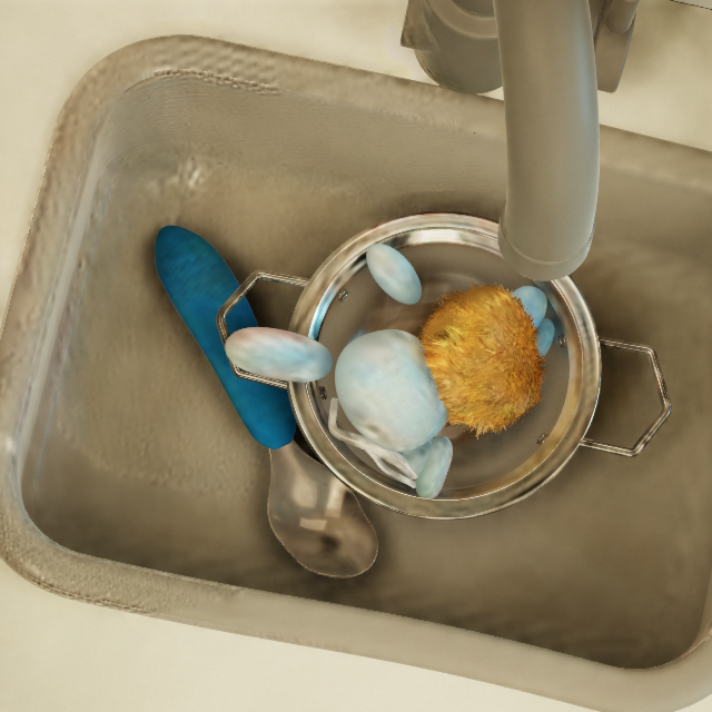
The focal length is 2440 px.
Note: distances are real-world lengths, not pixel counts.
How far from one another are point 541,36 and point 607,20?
141 mm

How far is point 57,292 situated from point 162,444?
0.266 feet

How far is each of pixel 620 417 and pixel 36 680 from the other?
220 millimetres

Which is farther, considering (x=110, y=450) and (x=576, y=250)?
(x=110, y=450)

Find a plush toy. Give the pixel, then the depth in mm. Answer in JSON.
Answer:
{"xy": [431, 388], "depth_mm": 769}

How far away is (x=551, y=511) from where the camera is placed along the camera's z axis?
2.668ft

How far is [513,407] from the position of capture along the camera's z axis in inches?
30.59

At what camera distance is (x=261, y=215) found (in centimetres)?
83.2

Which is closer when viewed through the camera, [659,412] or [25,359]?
[25,359]

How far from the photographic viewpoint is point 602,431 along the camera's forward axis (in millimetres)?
820

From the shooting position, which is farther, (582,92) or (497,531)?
(497,531)

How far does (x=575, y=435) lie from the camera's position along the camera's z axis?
78.6cm

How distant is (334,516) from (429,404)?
0.062 m

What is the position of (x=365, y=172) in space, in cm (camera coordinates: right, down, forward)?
(0.3, -6.2, 82.0)

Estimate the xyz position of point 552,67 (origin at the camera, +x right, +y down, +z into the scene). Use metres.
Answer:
(0.048, -0.071, 0.597)

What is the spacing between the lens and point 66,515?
806 millimetres

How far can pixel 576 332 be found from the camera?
0.795 metres

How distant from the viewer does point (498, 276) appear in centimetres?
81.1
